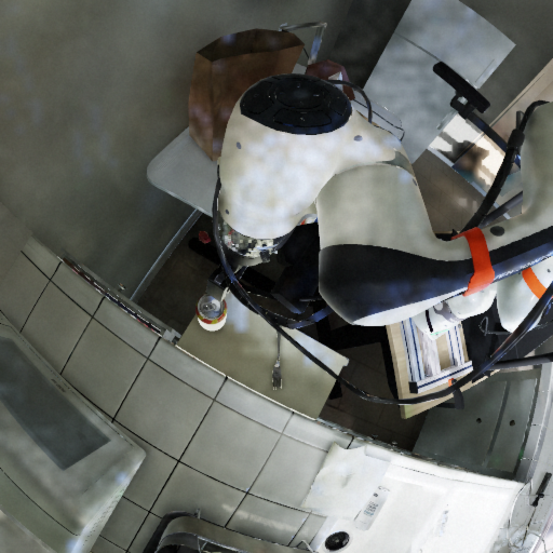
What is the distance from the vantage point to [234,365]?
23.94 inches

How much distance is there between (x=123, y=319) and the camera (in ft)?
1.609

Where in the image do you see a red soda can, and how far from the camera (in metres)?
(211, 321), 0.519 metres

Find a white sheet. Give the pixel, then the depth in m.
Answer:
(339, 494), 0.456 m

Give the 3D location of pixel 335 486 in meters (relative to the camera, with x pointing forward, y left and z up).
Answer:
(0.461, -0.129, -0.459)

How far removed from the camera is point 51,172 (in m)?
0.466

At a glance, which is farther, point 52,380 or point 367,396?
point 52,380

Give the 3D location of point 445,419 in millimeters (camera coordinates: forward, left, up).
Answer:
(1224, -989, -837)

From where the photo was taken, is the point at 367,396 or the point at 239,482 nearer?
the point at 367,396

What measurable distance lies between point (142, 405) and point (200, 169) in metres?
0.760

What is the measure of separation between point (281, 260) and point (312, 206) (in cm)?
8.0

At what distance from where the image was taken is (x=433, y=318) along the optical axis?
665 mm

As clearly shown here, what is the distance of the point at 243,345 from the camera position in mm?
629

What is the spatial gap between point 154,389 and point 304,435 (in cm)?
31.4

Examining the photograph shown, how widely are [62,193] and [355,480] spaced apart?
1.006m

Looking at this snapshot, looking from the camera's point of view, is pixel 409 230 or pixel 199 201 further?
pixel 199 201

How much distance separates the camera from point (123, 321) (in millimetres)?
490

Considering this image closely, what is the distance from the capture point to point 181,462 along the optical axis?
1.398 ft

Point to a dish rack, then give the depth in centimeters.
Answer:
[244,543], 31.7 centimeters

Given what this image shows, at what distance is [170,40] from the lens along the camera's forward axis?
0.528 metres
